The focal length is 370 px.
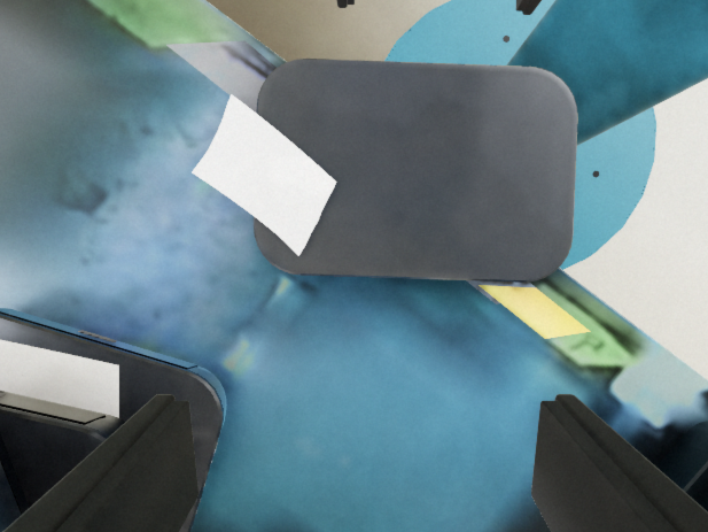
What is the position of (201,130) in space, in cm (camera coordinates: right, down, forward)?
(-8.9, -7.9, 21.8)

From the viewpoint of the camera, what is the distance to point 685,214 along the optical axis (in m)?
0.967

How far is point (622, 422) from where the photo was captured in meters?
0.217

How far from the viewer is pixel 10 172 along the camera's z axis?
22.1cm

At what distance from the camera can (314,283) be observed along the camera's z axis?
0.719ft

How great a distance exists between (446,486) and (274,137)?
0.721 ft

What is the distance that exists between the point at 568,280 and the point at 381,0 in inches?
40.75

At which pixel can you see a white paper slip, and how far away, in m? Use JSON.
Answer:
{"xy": [12, 359], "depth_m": 0.193}

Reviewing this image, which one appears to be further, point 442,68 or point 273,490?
point 273,490

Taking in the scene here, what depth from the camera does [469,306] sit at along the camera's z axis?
217mm

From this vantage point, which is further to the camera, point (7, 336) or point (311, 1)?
point (311, 1)

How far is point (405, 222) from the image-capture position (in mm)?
188

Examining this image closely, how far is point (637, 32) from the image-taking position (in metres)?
0.302

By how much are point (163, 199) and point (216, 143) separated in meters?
0.057

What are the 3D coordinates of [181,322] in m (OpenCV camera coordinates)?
(-0.101, 0.033, 0.221)

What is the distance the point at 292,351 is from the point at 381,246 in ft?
0.277

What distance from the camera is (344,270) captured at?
189 mm

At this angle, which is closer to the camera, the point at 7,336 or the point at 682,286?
the point at 7,336
